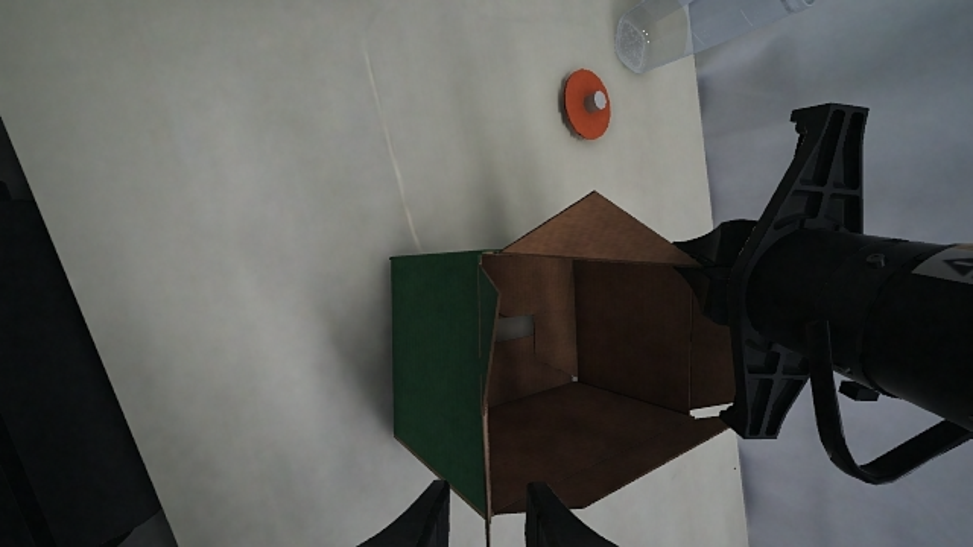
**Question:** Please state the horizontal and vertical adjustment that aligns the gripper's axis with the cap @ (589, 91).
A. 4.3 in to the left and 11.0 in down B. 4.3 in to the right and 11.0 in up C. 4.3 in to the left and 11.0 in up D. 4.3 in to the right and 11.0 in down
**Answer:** B.

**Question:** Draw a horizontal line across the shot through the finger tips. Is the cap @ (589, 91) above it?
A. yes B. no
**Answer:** A.

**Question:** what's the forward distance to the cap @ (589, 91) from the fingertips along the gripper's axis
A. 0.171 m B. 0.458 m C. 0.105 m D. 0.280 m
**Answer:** D.

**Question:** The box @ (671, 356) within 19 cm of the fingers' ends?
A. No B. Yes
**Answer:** A.

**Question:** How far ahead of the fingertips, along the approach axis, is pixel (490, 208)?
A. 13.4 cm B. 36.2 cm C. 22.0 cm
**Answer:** C.

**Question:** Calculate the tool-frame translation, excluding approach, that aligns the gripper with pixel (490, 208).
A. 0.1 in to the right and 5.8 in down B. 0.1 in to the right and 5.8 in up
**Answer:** B.

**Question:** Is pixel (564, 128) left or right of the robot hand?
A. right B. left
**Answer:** A.

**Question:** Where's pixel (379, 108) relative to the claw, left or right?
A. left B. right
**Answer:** A.

